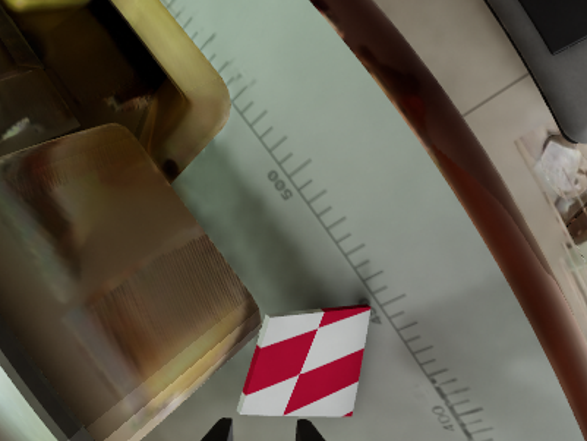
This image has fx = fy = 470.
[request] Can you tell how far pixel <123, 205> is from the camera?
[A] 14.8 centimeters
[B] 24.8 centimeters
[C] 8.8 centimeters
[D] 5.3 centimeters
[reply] A
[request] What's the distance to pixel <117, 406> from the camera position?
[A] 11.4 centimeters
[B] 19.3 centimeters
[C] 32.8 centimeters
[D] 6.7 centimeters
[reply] A
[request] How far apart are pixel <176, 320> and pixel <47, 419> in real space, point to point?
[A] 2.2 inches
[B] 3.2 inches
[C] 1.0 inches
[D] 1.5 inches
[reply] A
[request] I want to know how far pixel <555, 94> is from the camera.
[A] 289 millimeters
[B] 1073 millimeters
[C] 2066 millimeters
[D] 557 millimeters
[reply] D
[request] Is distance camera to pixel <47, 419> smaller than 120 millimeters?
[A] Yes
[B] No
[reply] A
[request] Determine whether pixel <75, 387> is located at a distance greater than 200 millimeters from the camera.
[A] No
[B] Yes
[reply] A
